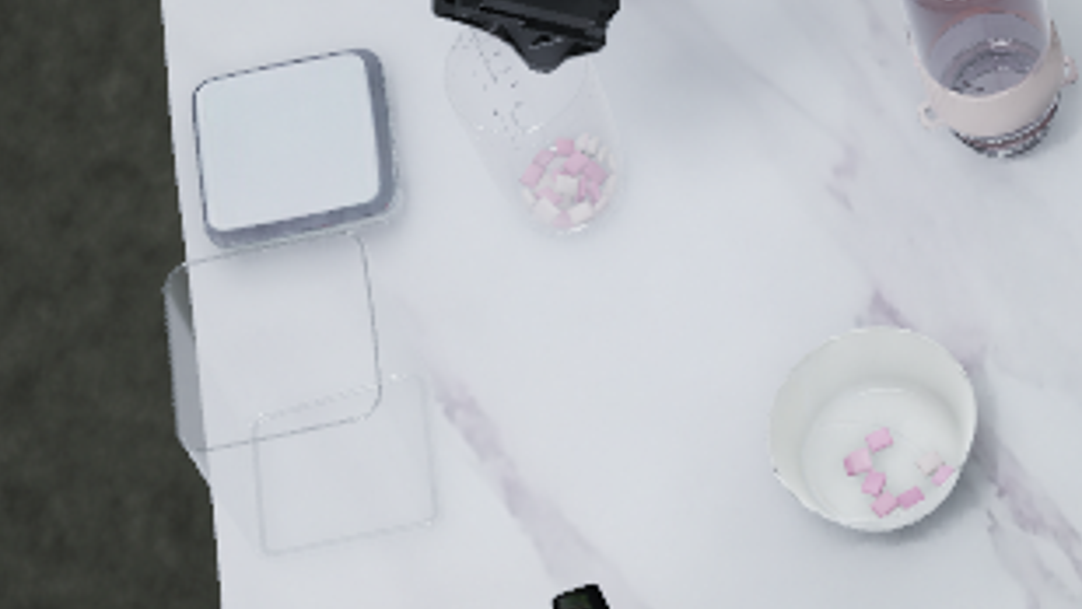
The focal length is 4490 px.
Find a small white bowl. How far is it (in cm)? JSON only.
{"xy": [912, 397], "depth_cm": 261.0}
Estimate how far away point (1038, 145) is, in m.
2.666
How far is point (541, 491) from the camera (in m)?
2.633
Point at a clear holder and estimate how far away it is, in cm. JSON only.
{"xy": [302, 456], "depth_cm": 251.5}
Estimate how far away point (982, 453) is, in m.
2.589
